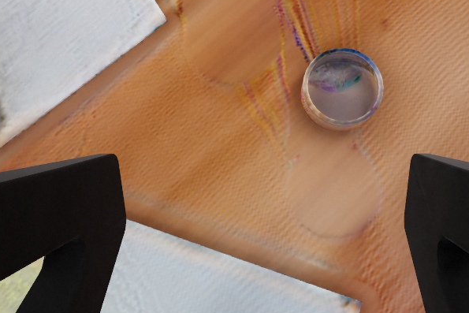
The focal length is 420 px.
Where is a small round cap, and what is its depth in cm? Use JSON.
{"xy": [333, 82], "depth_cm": 15.2}
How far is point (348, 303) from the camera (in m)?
0.135
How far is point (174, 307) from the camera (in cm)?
13.2
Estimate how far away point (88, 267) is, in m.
0.059
